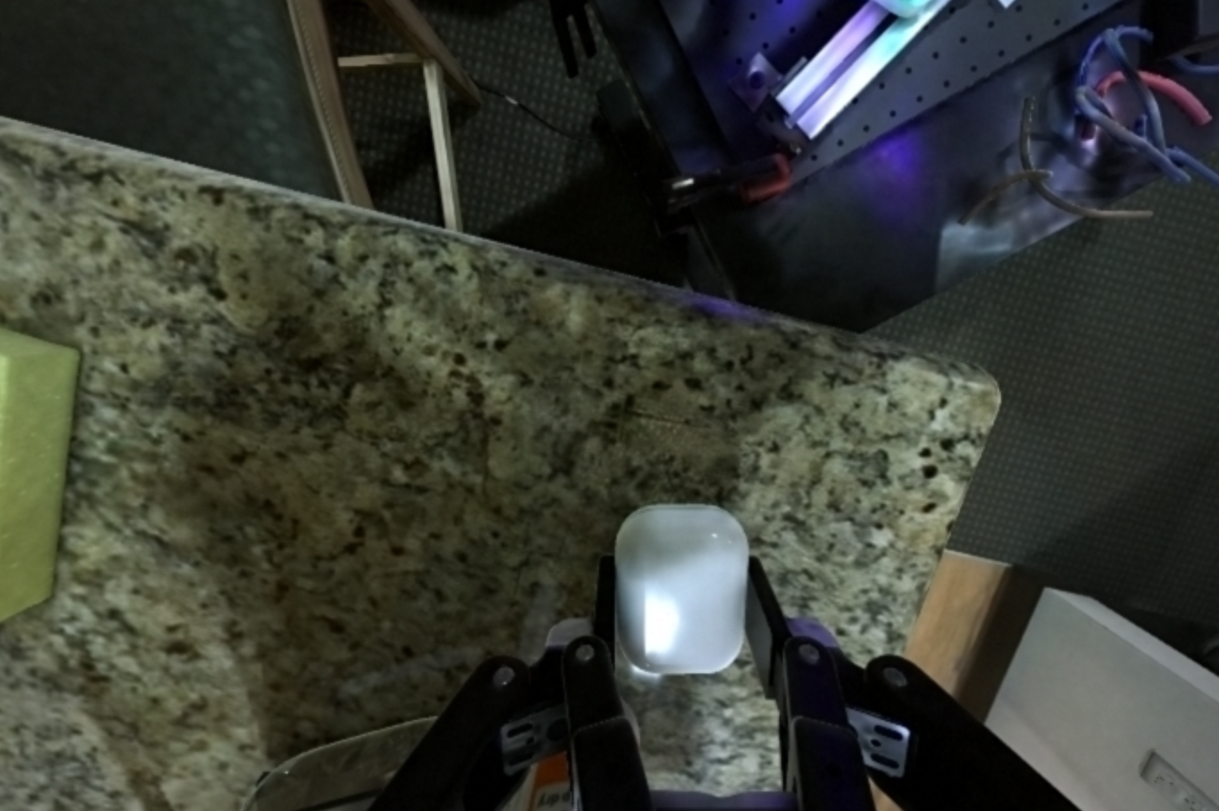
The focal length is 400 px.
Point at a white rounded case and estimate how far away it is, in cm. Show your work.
Position in the image: (667, 615)
Opposite edges: (681, 505), (681, 673)
Span in pixels = 673 - 505 = 168 px
Physical span ~ 5.6 cm
Depth = focal length * physical span / span in pixels = 400 * 5.6 / 168 = 13.3 cm
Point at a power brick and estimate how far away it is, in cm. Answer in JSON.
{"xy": [1207, 22], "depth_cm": 32.2}
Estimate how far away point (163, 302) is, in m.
0.158
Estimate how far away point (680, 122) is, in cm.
35.9
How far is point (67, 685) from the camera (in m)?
0.183
